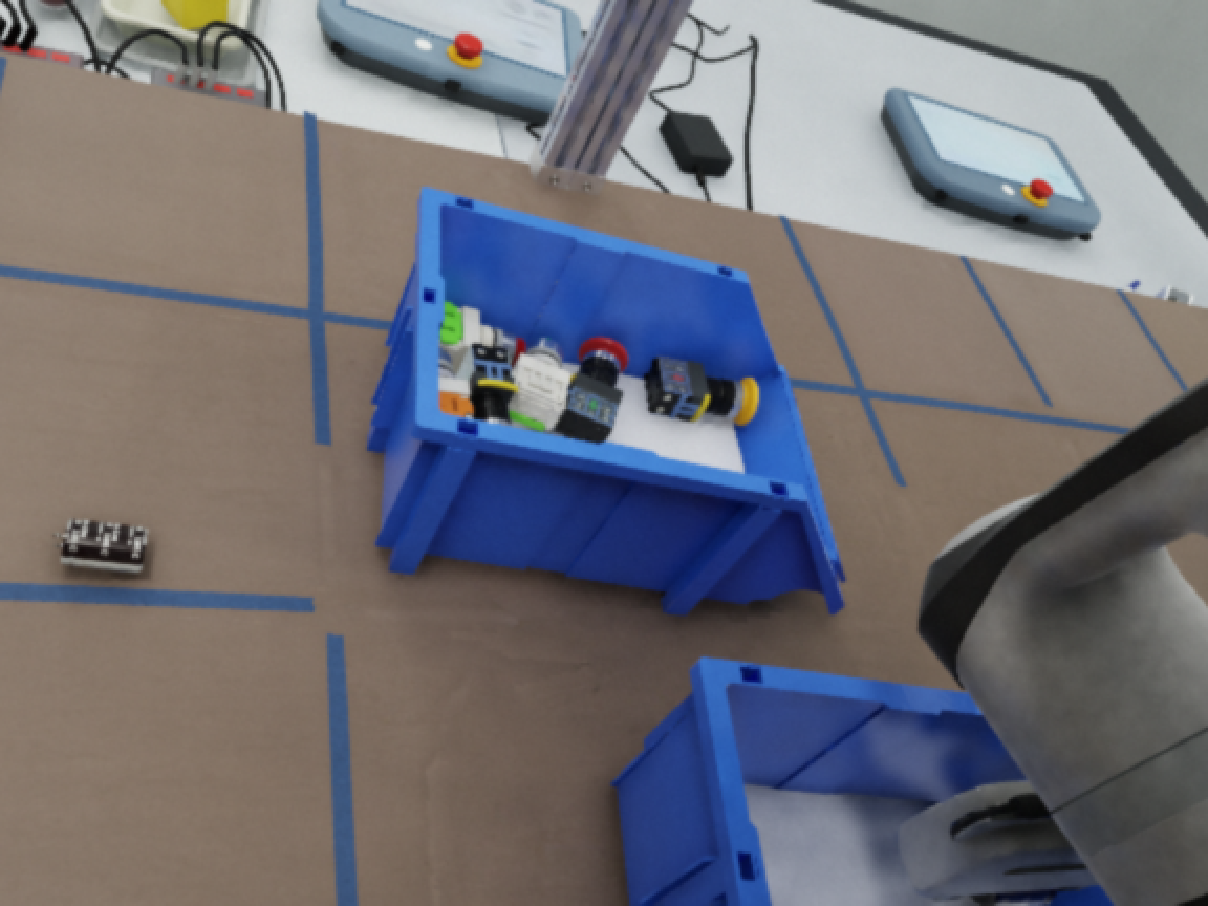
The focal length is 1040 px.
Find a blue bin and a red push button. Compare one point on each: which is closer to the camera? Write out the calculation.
Blue bin: at (779, 502), depth: about 60.8 cm
Red push button: at (586, 389), depth: about 71.9 cm
Compare the depths: 60.8 < 71.9
Answer: blue bin
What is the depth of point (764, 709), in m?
0.54
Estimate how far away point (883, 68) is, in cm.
159.6
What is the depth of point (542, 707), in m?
0.63
